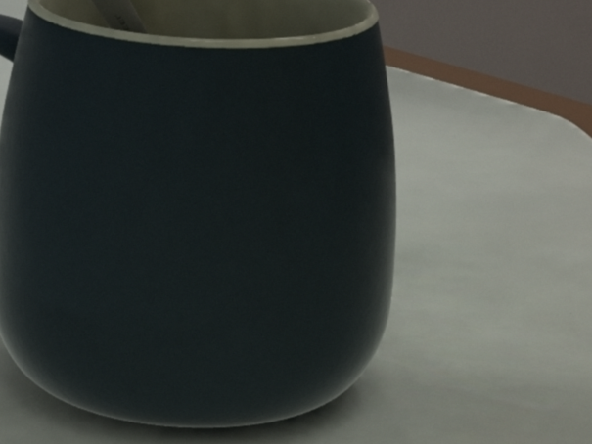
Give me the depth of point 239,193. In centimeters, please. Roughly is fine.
54 centimeters
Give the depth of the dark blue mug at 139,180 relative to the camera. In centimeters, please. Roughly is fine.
54 centimeters
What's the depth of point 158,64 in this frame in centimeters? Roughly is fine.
54 centimeters
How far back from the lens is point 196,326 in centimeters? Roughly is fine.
55 centimeters
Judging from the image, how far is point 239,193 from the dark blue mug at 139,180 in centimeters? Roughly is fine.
2 centimeters
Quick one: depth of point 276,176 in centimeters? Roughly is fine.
55 centimeters
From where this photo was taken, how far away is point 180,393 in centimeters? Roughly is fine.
56 centimeters
